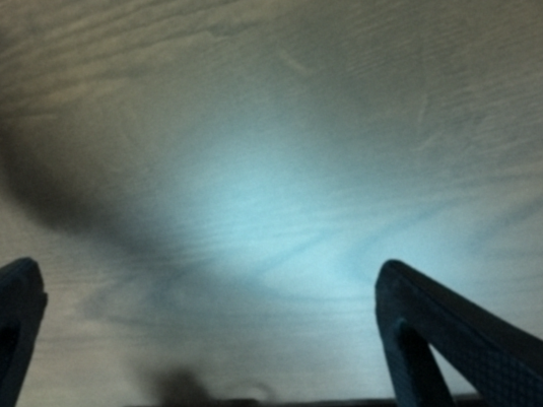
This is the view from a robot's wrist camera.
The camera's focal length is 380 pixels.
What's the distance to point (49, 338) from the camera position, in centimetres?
Depth: 46.0 centimetres.
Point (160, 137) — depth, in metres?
I'd say 0.325 metres.
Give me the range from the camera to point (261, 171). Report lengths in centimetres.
It's about 32.7 centimetres away.
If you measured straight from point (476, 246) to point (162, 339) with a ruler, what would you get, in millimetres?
330 millimetres or so.
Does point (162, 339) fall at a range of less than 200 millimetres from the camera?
no
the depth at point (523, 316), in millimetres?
It's about 354 millimetres away.
